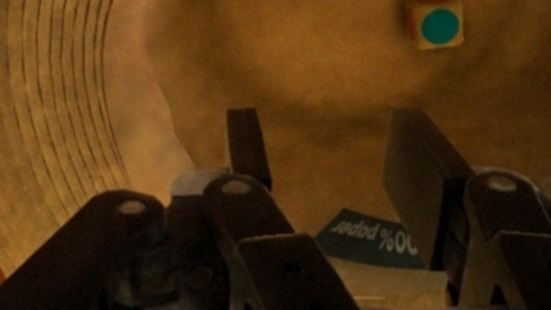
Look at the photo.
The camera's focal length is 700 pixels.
whether point (475, 252) is farther from the viewer than the die at (445, 26) no
whether point (32, 295) is farther from the viewer than point (321, 63) no
whether point (445, 223) is farther from the viewer than point (290, 176) no
